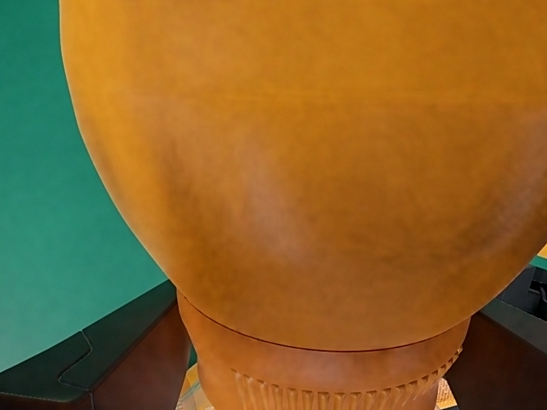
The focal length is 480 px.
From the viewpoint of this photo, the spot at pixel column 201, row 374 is 9.2 centimeters away.
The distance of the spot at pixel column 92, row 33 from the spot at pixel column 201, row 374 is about 6.5 centimeters.
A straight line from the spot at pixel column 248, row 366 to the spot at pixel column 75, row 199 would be 26.4 centimeters long.
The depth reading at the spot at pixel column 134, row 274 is 32.7 centimeters.
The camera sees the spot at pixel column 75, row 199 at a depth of 30.5 centimeters.
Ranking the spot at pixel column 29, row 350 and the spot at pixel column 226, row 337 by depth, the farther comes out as the spot at pixel column 29, row 350.
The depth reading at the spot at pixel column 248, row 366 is 7.3 centimeters.
